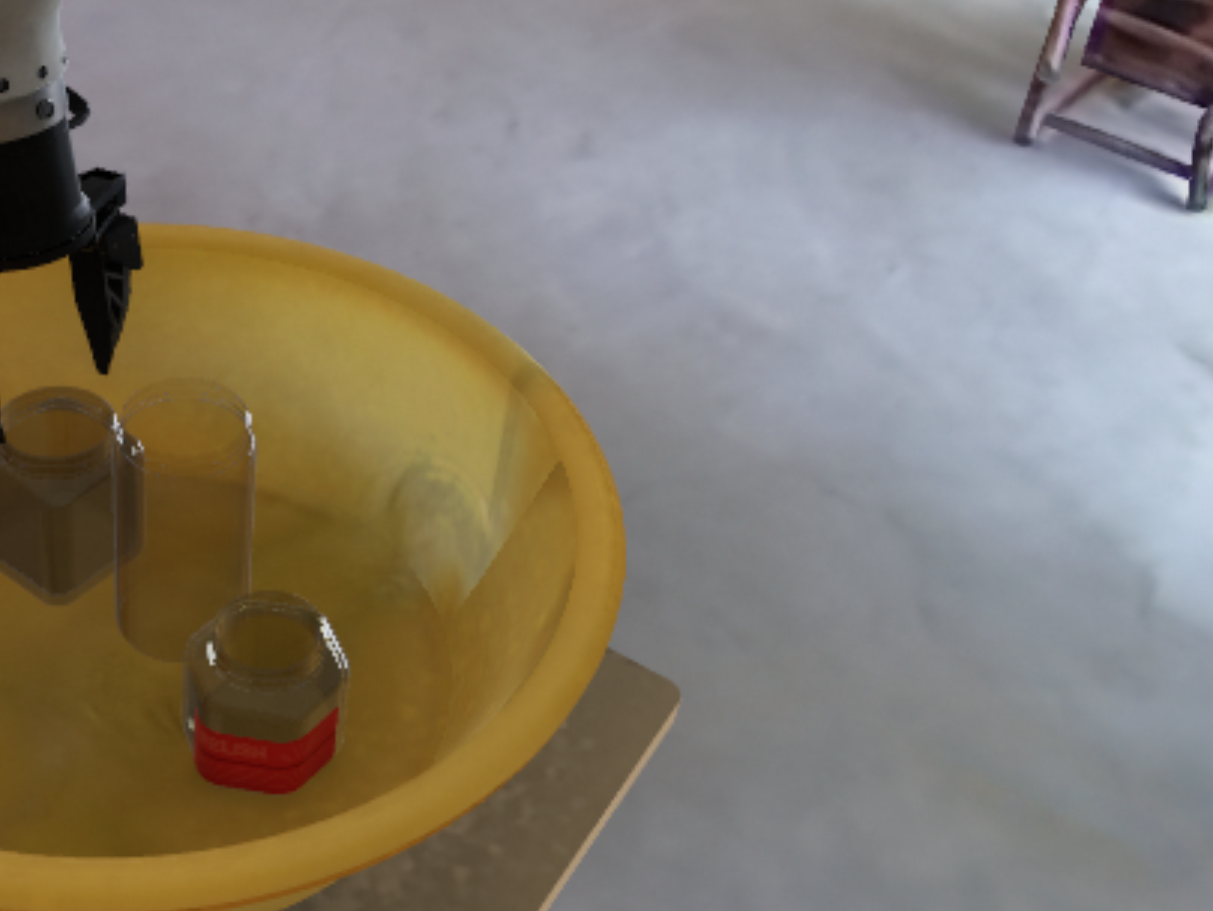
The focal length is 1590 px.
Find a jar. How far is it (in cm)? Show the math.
Location: (208, 474)
Edge pixels: (113, 519), (254, 519)
Size in pixels = 254 − 113 = 141 px
True size ≈ 7.3 cm
Distance from the camera = focal length × true size ÷ size in pixels = 1590 × 7.3 ÷ 141 = 82.3 cm
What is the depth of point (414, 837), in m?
0.652
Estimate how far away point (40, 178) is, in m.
0.777
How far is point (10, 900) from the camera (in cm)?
60.2
